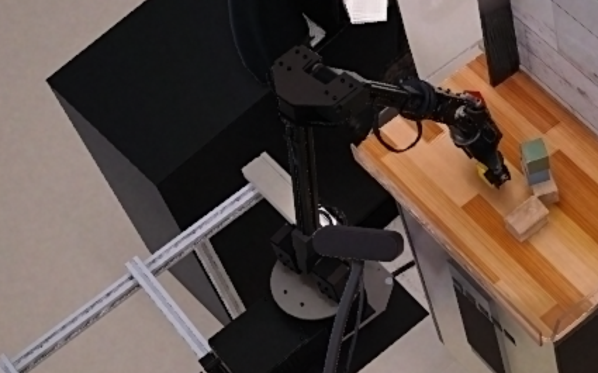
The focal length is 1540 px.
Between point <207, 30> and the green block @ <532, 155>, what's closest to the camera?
green block @ <532, 155>
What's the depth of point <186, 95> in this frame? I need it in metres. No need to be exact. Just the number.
2.2
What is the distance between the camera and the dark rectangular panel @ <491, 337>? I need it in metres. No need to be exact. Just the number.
2.1
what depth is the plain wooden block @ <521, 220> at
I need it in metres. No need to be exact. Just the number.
1.9
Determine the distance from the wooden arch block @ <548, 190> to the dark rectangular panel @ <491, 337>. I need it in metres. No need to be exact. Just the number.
0.3
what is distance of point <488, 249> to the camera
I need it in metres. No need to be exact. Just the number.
1.9
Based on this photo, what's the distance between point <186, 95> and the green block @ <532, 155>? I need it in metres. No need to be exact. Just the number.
0.6
